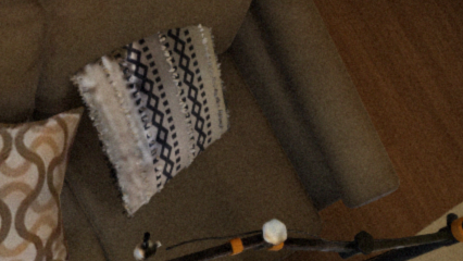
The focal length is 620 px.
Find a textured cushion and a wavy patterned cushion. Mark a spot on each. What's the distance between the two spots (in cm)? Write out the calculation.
Textured cushion: at (170, 101), depth: about 167.5 cm
Wavy patterned cushion: at (7, 201), depth: about 139.3 cm
Difference across the image: about 41.2 cm
Depth difference = 167.5 - 139.3 = 28.2 cm
Distance = sqrt(difference across the image^2 + depth difference^2) = sqrt(41.2^2 + 28.2^2) = 49.9 cm
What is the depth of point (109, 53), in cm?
158.0
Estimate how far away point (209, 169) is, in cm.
190.1
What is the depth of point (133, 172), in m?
1.62
